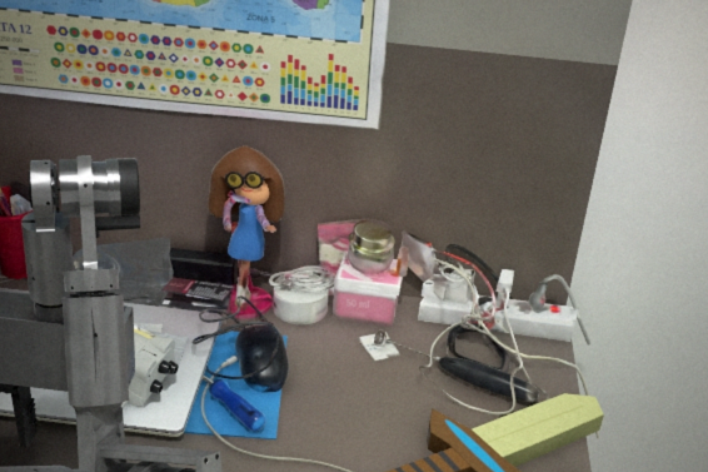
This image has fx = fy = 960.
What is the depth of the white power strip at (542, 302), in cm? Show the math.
Real span ≈ 8.3 cm
Edge pixels: (538, 336), (546, 282)
Apparent span = √((546 − 538)² + (336 − 282)²) = 55 px
Depth = focal length × real span ÷ apparent span = 960 × 8.3 ÷ 55 = 144.9 cm
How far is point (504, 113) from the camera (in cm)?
130.8
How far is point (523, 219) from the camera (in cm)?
140.1
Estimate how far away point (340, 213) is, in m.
1.43
